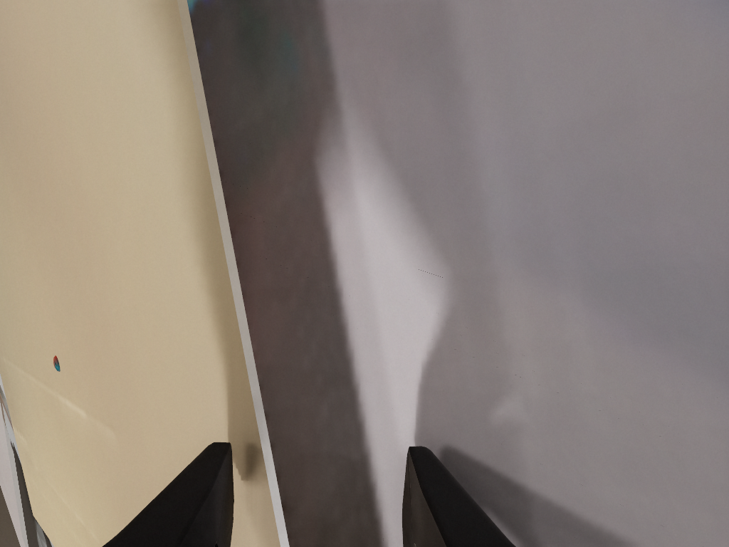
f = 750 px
| camera depth of the spot at pixel (x=206, y=420) | 12.7 centimeters |
| depth of the spot at pixel (x=243, y=268) | 16.5 centimeters |
| which farther the spot at pixel (x=359, y=315) vs the spot at pixel (x=484, y=266) | the spot at pixel (x=359, y=315) |
